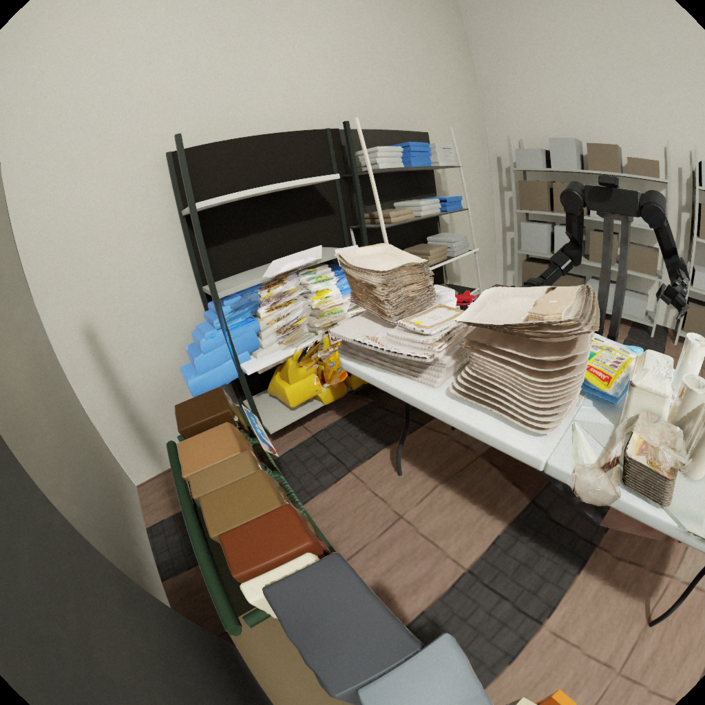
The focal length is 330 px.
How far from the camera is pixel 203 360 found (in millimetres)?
1554

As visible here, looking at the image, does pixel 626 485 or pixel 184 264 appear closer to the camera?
pixel 626 485

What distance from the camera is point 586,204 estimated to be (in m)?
1.111

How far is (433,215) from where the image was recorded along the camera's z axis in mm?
2223

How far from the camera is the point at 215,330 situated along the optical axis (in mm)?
1568

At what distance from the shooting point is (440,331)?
3.357ft

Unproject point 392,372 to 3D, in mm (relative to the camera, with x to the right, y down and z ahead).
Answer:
(145, 73, 1182)

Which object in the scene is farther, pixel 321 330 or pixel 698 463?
pixel 321 330

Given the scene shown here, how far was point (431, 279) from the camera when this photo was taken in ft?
3.931

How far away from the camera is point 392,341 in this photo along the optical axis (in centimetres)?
109.2

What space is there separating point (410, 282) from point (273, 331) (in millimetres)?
878

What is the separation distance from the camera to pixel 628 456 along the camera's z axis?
1.728 ft

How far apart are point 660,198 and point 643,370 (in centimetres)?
85.9

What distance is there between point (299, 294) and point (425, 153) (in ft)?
4.664

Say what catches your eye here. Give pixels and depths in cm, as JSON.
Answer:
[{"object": "bagged small trays", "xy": [659, 447], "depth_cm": 49.5}, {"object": "clear plastic bag", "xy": [598, 474], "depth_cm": 59.6}, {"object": "large cardboard tray", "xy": [497, 312], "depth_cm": 85.5}]

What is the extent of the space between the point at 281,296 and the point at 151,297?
77.2 cm

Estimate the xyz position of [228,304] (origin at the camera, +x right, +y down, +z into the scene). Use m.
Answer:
(-0.623, -0.241, 1.571)

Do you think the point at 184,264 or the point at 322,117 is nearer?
the point at 184,264
